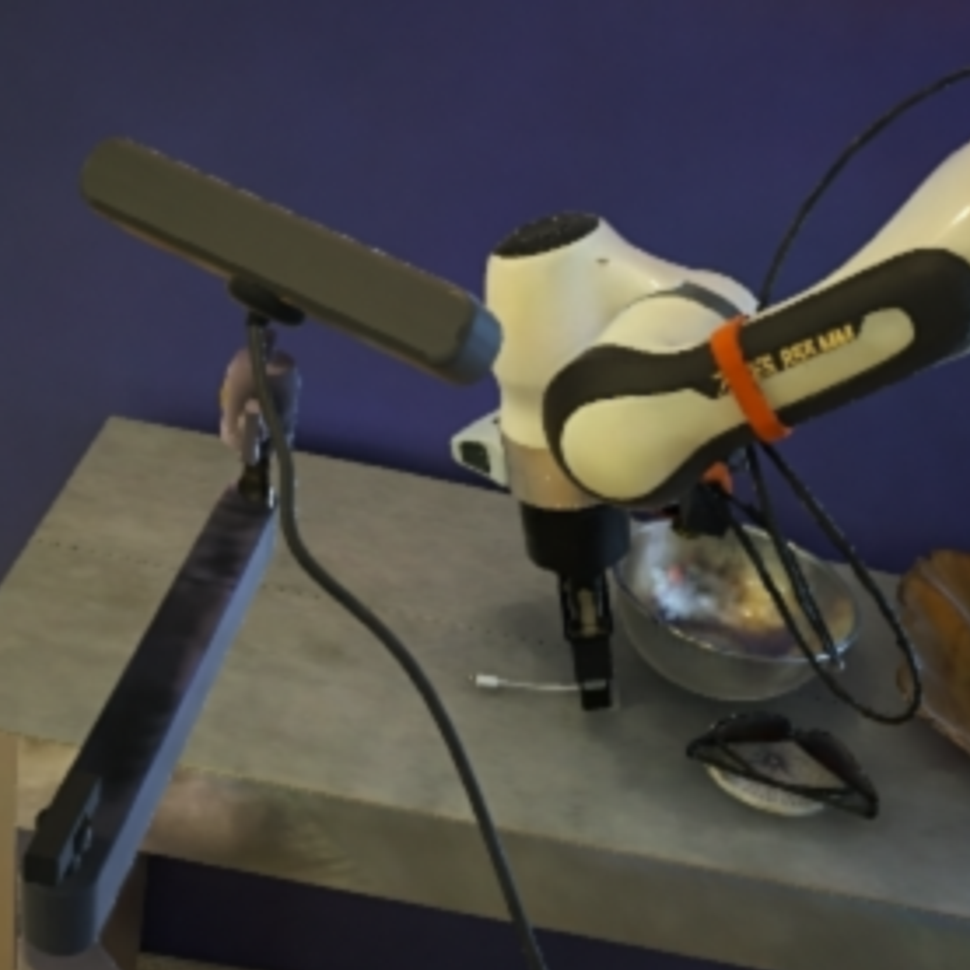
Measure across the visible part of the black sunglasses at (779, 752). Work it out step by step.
Real size ≈ 11.8 cm
Endpoints: (711, 730), (871, 783)
Apparent size = √((871 - 711)² + (783 - 730)²) = 169 px
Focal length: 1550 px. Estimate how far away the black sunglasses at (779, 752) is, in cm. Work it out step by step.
Depth = focal length × real size / apparent size = 1550 × 11.8 / 169 = 108.2 cm
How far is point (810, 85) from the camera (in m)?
1.18
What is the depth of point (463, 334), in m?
0.54
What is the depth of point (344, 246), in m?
0.55
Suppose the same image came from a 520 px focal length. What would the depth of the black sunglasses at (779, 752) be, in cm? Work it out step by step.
Depth = focal length × real size / apparent size = 520 × 11.8 / 169 = 36.3 cm
